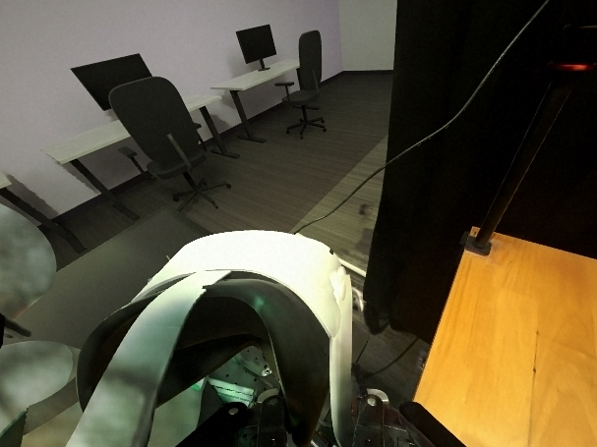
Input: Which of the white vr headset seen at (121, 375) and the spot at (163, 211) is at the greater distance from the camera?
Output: the spot at (163, 211)
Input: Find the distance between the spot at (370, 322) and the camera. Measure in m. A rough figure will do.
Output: approximately 1.20 m
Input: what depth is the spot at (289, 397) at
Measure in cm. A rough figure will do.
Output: approximately 11 cm
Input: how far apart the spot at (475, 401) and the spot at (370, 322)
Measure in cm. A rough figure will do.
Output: approximately 99 cm
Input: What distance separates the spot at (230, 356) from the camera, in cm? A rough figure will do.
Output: approximately 20 cm
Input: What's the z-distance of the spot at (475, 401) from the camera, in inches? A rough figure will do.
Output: approximately 11 in
